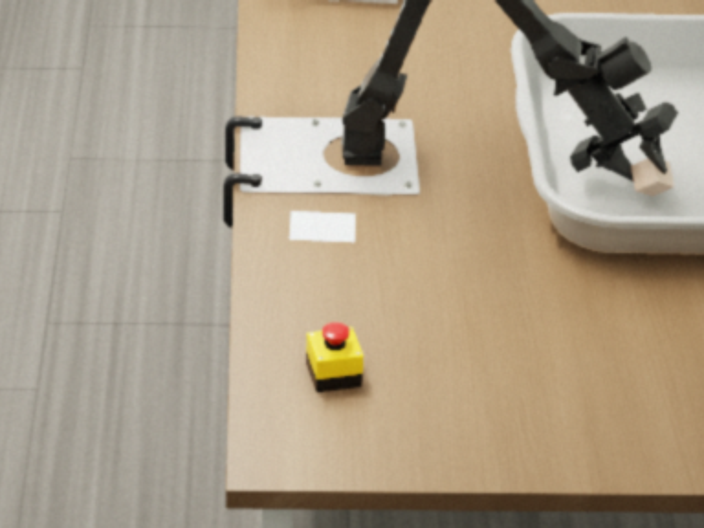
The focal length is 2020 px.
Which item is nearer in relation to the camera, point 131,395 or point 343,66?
point 343,66

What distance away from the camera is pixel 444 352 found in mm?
2941

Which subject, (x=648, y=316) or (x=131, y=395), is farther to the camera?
(x=131, y=395)

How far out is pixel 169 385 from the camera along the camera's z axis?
3991 millimetres

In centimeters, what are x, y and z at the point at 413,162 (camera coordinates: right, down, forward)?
(10.1, -16.7, 332.5)

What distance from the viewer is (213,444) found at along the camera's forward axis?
385.9 cm

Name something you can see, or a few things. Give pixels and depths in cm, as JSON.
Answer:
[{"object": "wooden cube", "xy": [644, 169], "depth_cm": 322.3}, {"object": "stop button", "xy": [345, 369], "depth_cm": 284.2}]

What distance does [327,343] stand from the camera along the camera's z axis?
2845 mm

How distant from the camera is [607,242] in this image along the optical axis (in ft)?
10.211

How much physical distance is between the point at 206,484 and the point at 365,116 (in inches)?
34.88

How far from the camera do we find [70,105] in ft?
15.721

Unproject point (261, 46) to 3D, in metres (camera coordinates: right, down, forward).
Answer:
(-0.162, -0.388, 3.609)

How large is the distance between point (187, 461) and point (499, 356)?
1.052 meters

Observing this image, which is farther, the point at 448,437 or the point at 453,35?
the point at 453,35

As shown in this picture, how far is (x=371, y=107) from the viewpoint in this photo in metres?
3.231

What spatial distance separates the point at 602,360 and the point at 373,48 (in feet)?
3.005

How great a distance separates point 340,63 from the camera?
3.574 metres

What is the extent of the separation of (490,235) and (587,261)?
0.520 ft
